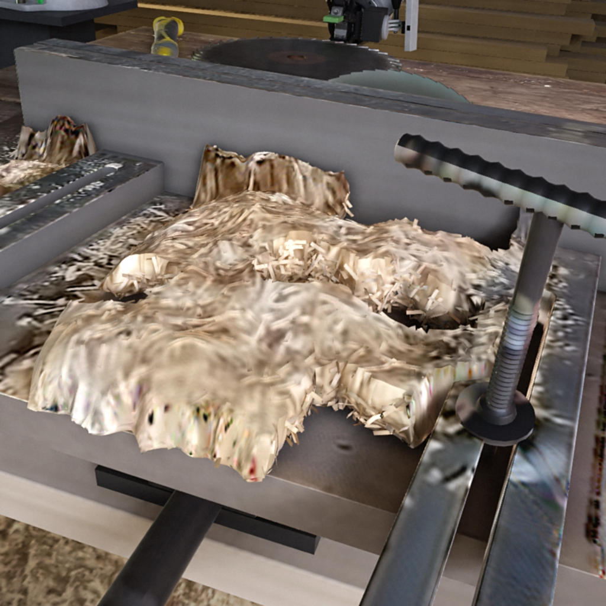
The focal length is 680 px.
[request] Figure out the depth difference between the surface at x=406, y=299 and the closer surface at x=456, y=151
Measure in centimeters. Number only.
[reply] 14.5
[request] Which sits in front relative to the camera, the surface at x=468, y=587 or the surface at x=401, y=399?
[reply] surface at x=401, y=399
[request] Depth ordering question: the surface at x=318, y=347 in front of the surface at x=165, y=138 relative to the camera? Answer yes or no.
[reply] yes
[request] what depth is the surface at x=229, y=287 at
Measure in centimeters. Number only.
[reply] 32.5
